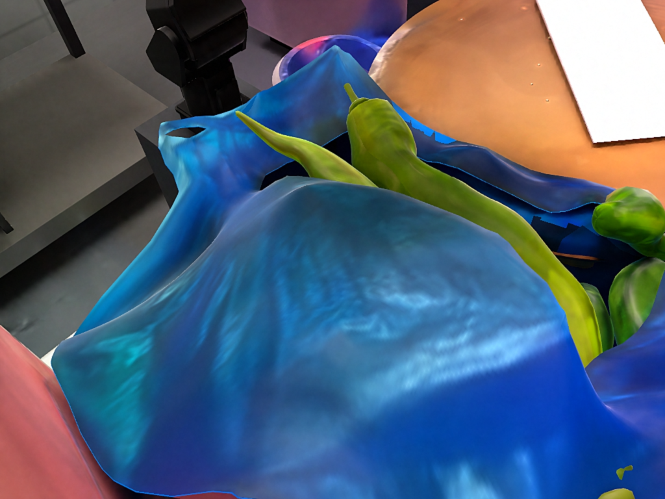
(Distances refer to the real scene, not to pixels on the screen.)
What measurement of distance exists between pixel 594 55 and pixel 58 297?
1447 millimetres

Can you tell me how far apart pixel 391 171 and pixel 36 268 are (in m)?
1.511

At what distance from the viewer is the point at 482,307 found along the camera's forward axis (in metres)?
0.222

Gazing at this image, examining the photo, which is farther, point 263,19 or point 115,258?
point 263,19

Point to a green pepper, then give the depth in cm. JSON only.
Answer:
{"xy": [310, 153], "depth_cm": 35.4}

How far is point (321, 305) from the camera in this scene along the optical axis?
0.742 ft

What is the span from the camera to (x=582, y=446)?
20.1 centimetres

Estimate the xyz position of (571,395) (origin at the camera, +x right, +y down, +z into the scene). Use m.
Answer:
(0.087, 0.053, 0.205)

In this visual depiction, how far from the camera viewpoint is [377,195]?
0.921 ft

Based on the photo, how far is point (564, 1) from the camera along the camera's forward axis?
54.3 centimetres

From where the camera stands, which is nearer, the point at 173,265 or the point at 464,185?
the point at 464,185

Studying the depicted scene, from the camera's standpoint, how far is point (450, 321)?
21.7 cm

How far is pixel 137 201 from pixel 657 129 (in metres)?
1.538

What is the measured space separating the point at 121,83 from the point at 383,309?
1.750 m

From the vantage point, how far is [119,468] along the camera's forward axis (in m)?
0.233

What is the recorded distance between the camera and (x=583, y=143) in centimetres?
44.5

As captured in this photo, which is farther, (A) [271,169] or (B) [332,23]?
(B) [332,23]

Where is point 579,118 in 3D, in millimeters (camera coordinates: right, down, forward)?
(204, -108, 464)
